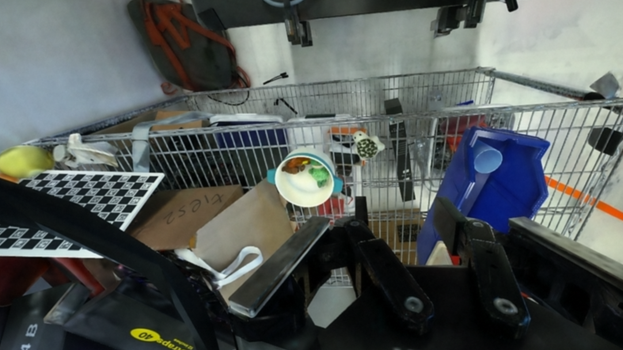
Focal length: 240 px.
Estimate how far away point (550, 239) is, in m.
0.099
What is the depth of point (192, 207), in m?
0.525
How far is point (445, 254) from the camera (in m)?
0.445
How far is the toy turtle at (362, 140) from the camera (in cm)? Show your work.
Physical size ≈ 6.4 cm
Edges: (355, 132), (375, 155)
Size in pixels = sqrt((375 - 355)^2 + (155 - 132)^2) = 30 px
Distance from the camera = focal length * physical size / size in pixels = 240 * 6.4 / 30 = 51.2 cm
